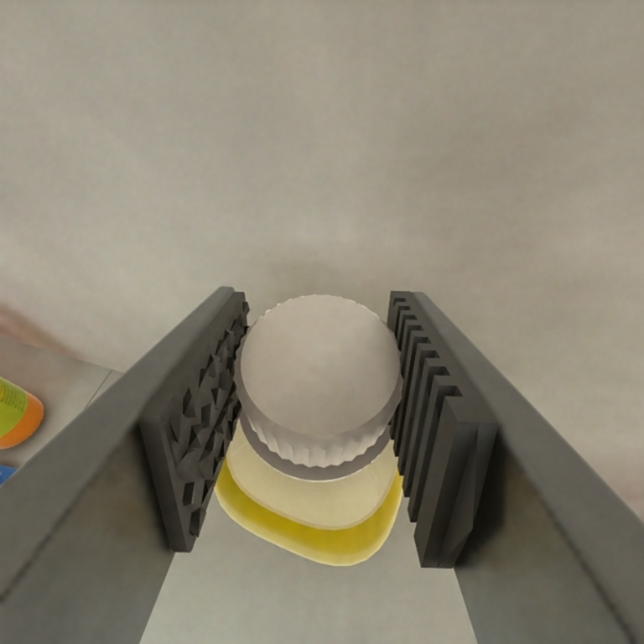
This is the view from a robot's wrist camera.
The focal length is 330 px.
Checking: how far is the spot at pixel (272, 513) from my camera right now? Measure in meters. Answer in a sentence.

Along the camera's viewing axis, the spot at pixel (272, 513) is 0.077 meters out.

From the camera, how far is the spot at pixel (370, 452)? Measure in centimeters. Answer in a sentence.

The spot at pixel (370, 452) is at a depth of 6.4 centimeters.

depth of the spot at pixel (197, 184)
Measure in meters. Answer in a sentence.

The distance between the lens and the spot at pixel (197, 184) is 0.104 meters.

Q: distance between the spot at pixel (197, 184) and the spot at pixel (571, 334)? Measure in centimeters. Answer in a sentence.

The segment joining the spot at pixel (197, 184) and the spot at pixel (571, 334) has a length of 13.1 centimeters.

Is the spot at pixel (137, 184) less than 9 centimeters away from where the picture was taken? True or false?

false

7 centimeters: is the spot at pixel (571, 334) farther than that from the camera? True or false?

true

